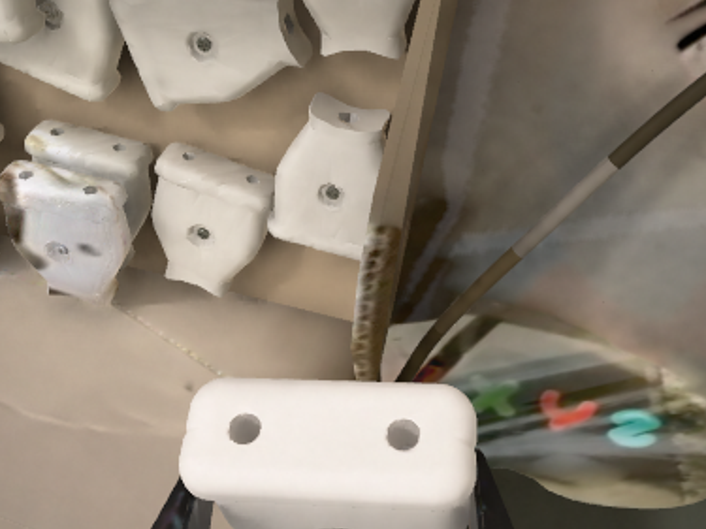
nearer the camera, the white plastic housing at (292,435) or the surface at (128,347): the white plastic housing at (292,435)
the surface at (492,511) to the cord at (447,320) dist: 14.2 cm
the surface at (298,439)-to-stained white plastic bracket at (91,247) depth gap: 15.1 cm
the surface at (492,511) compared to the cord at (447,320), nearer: the surface at (492,511)
